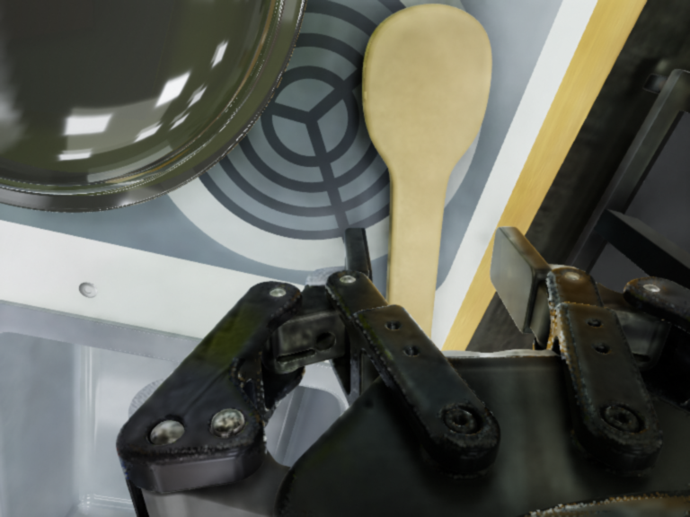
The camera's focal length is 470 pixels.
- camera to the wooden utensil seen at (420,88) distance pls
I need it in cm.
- About 14.6 centimetres.
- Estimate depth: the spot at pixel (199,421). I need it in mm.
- About 80 millimetres.
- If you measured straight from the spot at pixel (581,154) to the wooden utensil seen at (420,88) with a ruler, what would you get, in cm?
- About 104.8 centimetres.
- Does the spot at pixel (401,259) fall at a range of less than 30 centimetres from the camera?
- Yes.
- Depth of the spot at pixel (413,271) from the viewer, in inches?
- About 6.9 inches.
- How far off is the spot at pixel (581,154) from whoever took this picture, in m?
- About 1.047 metres.
